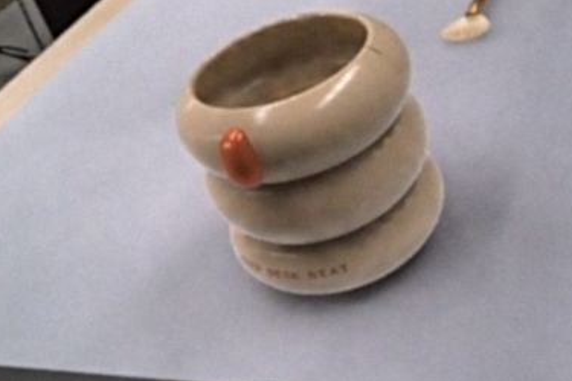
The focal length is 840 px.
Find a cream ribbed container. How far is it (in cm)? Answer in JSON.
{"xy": [342, 144], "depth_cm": 32.7}
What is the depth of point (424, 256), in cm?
38.1
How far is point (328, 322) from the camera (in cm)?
36.7
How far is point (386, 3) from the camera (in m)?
0.62
